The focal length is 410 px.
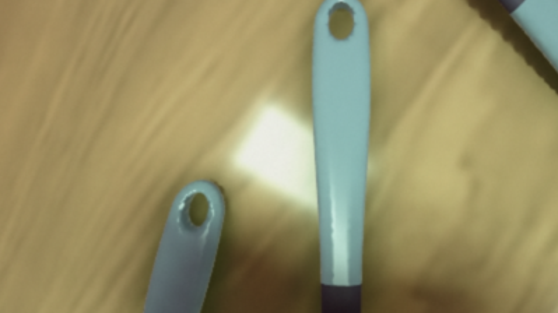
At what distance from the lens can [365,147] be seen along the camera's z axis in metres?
0.154

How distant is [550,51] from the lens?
0.463 feet

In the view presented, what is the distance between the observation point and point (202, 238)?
16.6 centimetres

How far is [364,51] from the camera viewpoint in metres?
0.157

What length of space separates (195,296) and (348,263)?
63 mm

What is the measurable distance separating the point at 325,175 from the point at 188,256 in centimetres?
6.4

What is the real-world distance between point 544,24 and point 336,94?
78mm

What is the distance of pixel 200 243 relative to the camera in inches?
6.53

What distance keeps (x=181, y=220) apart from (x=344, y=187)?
6.7cm

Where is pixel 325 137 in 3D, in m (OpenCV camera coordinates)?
(0.018, -0.007, 0.156)

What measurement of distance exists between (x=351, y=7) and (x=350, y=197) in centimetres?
7.4

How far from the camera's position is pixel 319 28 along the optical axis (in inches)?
6.33

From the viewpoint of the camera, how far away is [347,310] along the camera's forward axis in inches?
5.76

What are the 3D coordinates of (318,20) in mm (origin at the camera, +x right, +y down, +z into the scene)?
(16, -53, 162)

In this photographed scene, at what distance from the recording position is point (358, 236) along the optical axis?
0.493 feet

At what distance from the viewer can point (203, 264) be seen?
16.6 cm

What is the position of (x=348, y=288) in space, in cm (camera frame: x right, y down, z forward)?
(2.6, 4.8, 14.7)
